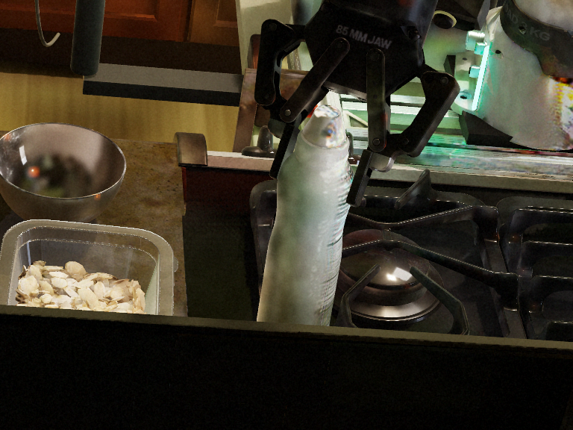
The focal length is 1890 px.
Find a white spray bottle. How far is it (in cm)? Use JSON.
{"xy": [295, 245], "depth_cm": 128.9}
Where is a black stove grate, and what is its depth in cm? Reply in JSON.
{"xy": [508, 295], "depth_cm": 165.0}
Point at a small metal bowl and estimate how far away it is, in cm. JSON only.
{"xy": [55, 163], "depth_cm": 176.0}
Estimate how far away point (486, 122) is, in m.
2.042
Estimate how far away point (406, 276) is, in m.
1.666
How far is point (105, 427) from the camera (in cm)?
119.9
